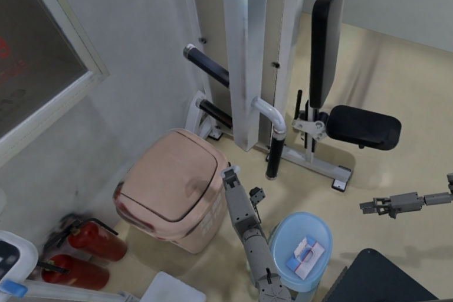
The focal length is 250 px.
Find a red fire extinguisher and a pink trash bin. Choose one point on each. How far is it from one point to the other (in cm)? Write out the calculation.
Red fire extinguisher: at (87, 236), depth: about 118.2 cm
Pink trash bin: at (163, 196), depth: about 103.2 cm
Difference across the image: about 46.7 cm
Depth difference = 118.2 - 103.2 = 15.0 cm
Total distance = sqrt(difference across the image^2 + depth difference^2) = sqrt(46.7^2 + 15.0^2) = 49.0 cm
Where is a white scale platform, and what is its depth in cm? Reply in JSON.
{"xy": [171, 300], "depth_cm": 130.8}
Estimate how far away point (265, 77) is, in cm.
131.6
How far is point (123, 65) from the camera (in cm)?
119.0
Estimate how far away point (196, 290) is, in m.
1.337
